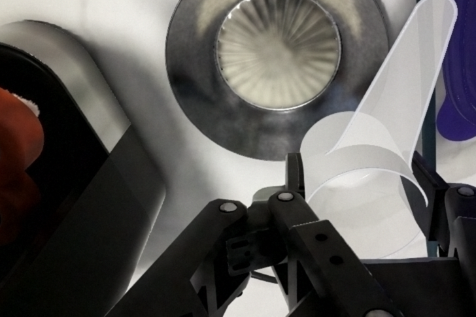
Operator: Say whether the arm needs to shift left or right to align with the heart shaped cookie cutter at x=4, y=104.
A: left
B: right
Robot: A
Operator: how much further does the gripper need to advance to be level with the heart shaped cookie cutter at x=4, y=104
A: 0.9 in
B: 1.3 in
Robot: A
Operator: In the gripper's own coordinates, how far up or down is the heart shaped cookie cutter at x=4, y=104 from its approach axis?
A: up 1.0 in
B: down 1.0 in
Robot: A
